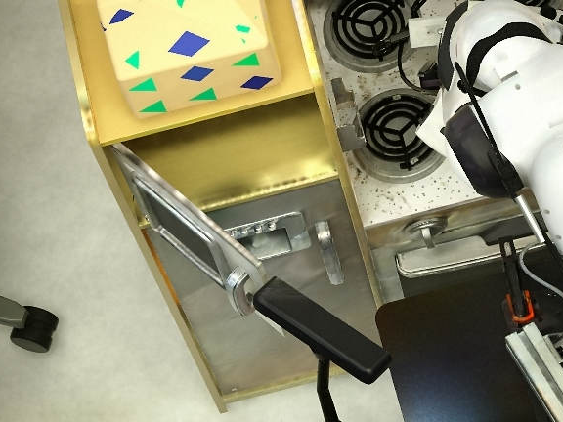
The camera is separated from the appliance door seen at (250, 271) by 10.7 feet.
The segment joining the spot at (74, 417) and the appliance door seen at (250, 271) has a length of 3.4 feet.
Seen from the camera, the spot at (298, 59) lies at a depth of 10.8 feet.
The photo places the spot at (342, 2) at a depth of 12.4 feet.
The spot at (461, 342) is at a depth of 11.3 feet.
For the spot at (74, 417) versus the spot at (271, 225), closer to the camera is the spot at (271, 225).
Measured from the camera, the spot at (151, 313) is 14.1 feet away.
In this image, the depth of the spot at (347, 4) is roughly 12.5 feet.
